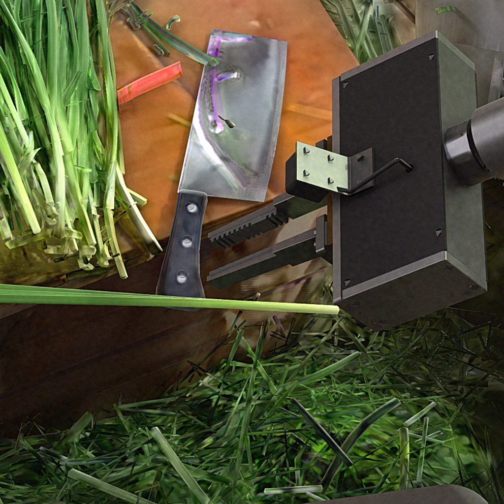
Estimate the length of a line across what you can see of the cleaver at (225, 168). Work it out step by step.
Real size ≈ 6.7 cm
Edges: (184, 160), (269, 178)
Size in the image = √((269 − 184)² + (178 − 160)²) = 87 px
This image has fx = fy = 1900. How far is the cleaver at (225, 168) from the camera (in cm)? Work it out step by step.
Depth = focal length × real size ÷ size in the image = 1900 × 6.7 ÷ 87 = 146.3 cm
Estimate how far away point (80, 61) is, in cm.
147.5
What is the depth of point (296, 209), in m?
1.166
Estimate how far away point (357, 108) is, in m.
1.134
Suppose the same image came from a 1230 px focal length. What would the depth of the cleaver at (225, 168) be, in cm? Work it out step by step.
Depth = focal length × real size ÷ size in the image = 1230 × 6.7 ÷ 87 = 94.7 cm
